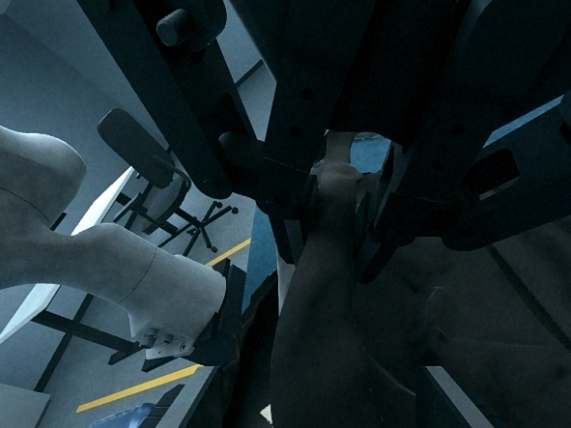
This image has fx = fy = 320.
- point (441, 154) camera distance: 62 mm
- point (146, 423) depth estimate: 81 mm
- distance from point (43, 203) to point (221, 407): 477 mm
